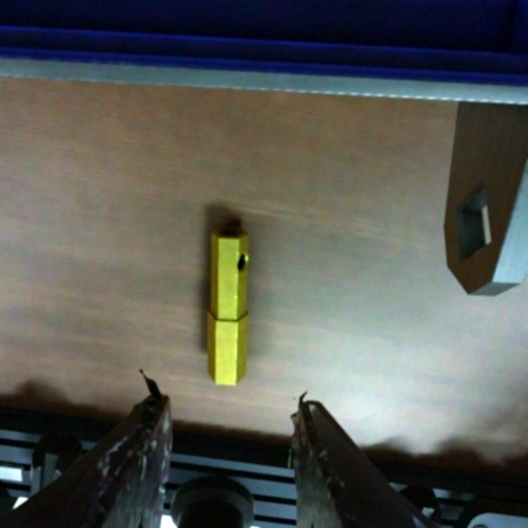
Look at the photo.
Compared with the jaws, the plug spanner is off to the left.
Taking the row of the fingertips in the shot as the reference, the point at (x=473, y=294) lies above it.
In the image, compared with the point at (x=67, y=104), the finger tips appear lower.
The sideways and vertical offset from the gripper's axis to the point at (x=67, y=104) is 82 millimetres left and 46 millimetres up.
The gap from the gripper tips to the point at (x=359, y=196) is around 156 millimetres.
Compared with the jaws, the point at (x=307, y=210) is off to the right.
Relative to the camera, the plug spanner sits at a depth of 233 millimetres.
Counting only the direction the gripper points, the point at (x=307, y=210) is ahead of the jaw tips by 147 millimetres.
